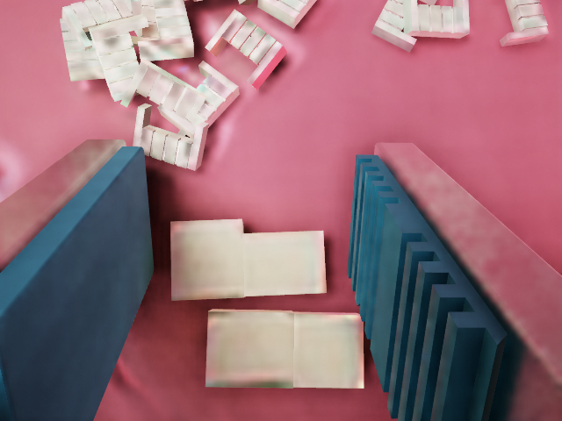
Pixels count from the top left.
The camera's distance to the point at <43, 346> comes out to 0.042 m.
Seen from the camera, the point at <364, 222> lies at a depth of 0.071 m.
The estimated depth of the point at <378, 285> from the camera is 0.062 m.
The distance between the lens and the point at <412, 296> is 0.050 m.
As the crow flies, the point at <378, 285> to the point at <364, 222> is 0.011 m.
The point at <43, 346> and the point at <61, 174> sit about 0.026 m from each other.
